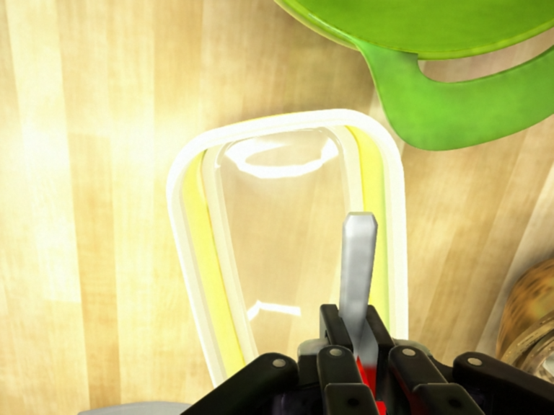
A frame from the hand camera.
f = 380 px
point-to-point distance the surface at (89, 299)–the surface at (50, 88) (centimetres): 15.0
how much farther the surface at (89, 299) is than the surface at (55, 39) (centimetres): 6.8
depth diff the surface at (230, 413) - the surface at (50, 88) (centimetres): -12.8
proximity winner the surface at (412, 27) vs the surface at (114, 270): surface at (412, 27)
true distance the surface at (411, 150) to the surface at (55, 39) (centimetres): 22.1
